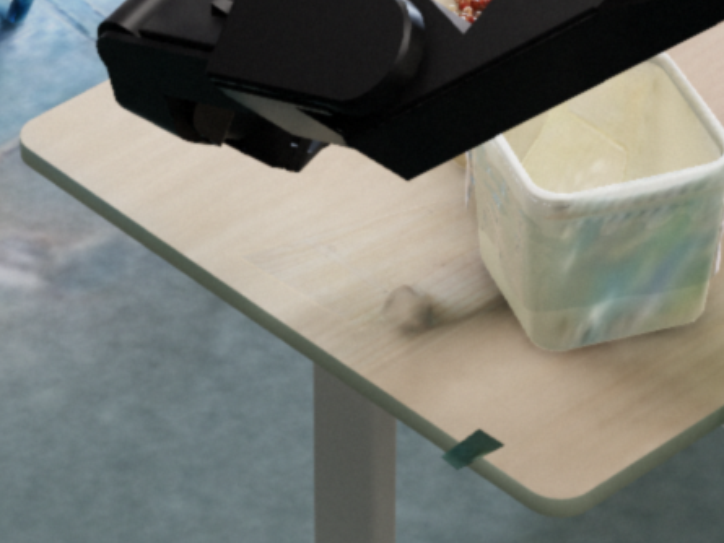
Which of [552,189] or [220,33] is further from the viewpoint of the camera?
[552,189]

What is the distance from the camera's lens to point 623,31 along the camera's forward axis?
251.0 centimetres

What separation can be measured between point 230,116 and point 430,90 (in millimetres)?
327

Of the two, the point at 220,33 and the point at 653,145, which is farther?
the point at 653,145

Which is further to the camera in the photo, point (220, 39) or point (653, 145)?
point (653, 145)

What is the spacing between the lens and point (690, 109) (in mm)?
3012

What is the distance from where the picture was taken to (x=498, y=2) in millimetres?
2545

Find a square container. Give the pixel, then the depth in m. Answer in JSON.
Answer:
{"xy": [591, 256], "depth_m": 2.957}

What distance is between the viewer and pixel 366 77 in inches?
101.00

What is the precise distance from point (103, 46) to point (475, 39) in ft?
1.140

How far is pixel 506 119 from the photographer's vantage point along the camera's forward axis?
2.580 m

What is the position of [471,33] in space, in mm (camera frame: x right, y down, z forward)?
(66, -145, 2550)

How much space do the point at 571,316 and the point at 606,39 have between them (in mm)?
509

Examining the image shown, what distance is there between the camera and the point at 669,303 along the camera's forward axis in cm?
302.0

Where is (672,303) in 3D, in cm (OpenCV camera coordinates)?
(22.3, 2.3, 302.1)

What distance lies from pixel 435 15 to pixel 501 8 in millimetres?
53

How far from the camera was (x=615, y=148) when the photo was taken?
10.154ft

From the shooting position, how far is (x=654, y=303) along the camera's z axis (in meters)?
3.015
